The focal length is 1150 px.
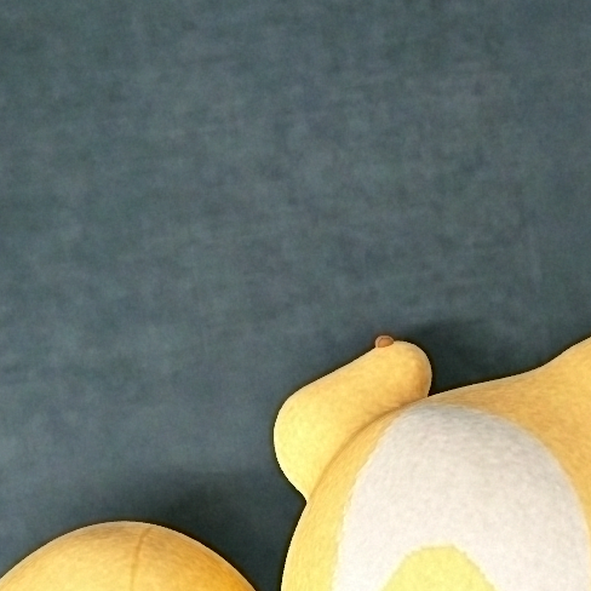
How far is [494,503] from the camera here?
241 mm

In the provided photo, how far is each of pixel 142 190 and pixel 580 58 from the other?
13.3 cm

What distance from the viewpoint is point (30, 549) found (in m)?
0.35

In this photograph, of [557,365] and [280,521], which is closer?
[557,365]

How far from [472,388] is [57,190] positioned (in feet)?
0.45

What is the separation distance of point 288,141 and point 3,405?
11.5cm

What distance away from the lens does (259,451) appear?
1.127 ft

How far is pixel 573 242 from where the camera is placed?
33.6cm

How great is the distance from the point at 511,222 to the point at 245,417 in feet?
0.32

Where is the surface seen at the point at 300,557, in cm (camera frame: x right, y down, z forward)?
(0.1, 6.2, 27.1)

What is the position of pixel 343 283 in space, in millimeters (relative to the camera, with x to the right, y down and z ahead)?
(14, -3, 339)

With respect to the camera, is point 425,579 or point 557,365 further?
point 557,365

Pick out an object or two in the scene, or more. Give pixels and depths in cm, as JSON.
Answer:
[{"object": "yellow plush toy", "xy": [583, 578], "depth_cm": 23.5}]

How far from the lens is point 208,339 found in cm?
34.2

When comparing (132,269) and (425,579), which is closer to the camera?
(425,579)

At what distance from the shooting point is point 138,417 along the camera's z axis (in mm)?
344

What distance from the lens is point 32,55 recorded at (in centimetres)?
33.8

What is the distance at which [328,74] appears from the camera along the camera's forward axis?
0.34 meters
